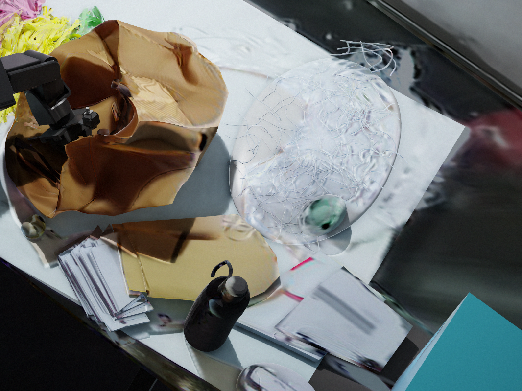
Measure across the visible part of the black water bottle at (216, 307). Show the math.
Real size ≈ 9.2 cm
Edges: (197, 296), (237, 319)
Size in the image = √((237 − 197)² + (319 − 296)²) = 46 px
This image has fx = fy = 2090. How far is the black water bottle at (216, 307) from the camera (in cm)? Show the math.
Distance = focal length × real size / size in the image = 2090 × 9.2 / 46 = 418.0 cm
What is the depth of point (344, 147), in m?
4.51
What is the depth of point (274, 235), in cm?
437.0
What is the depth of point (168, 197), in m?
4.18
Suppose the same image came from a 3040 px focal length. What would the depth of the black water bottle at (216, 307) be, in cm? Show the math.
Distance = focal length × real size / size in the image = 3040 × 9.2 / 46 = 608.0 cm
